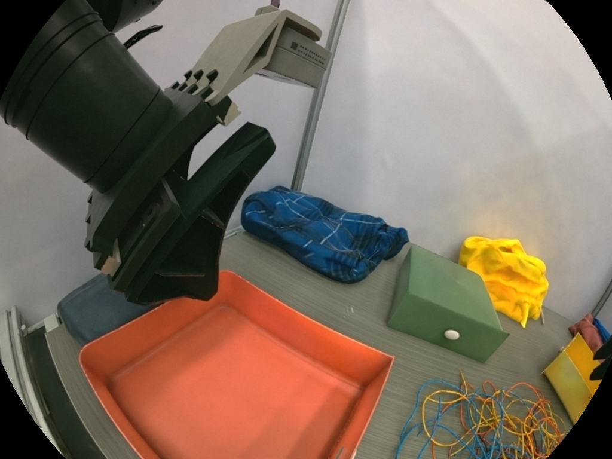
In this photo, of the spot at pixel 484,246 and the spot at pixel 418,146, the one closer to the camera is the spot at pixel 484,246.
The 3D distance between the green box at 453,296 and the yellow crumpled cloth at 517,299 comes to 32.3 cm.
The camera is separated from the green box at 453,296 by 28.0 cm.
